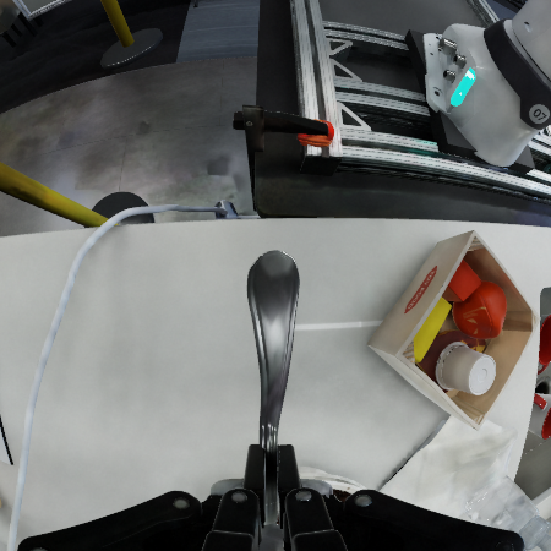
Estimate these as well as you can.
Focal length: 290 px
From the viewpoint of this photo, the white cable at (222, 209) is 45 cm away.
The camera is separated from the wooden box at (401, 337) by 21 cm.
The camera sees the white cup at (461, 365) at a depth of 21 cm.
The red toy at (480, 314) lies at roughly 22 cm from the camera.
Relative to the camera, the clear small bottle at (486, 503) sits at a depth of 21 cm.
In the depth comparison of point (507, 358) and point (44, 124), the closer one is point (507, 358).
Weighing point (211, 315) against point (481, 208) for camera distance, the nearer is point (211, 315).
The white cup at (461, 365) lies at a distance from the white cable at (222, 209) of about 39 cm.
